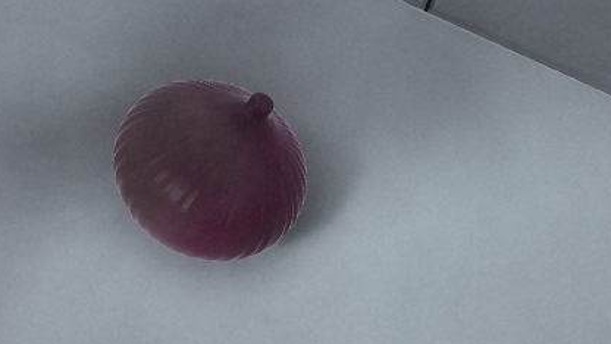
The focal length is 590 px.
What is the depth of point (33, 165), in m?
0.255
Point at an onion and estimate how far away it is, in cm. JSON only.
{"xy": [207, 140], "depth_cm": 20.3}
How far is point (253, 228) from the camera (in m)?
0.211
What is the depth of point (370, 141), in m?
0.290
